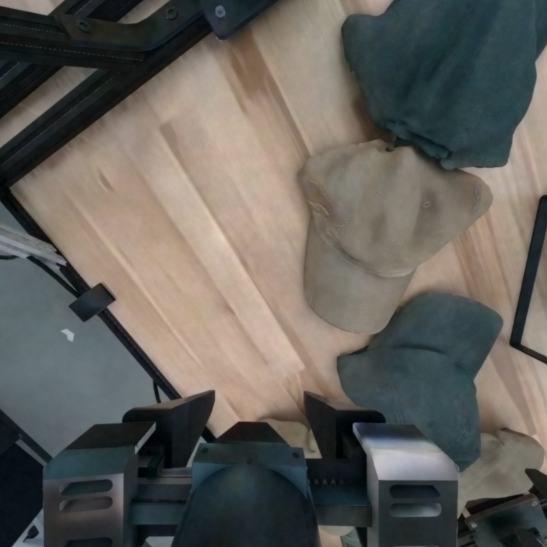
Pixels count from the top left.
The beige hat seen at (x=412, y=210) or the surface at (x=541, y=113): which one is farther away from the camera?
The surface at (x=541, y=113) is more distant.

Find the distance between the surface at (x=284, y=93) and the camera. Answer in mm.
Around 235mm.

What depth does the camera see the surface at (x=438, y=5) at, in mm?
I'd say 177mm.

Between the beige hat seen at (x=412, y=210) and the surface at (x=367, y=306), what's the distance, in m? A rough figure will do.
~0.11m

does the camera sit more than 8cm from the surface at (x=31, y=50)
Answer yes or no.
yes

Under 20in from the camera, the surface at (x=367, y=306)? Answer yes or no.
yes

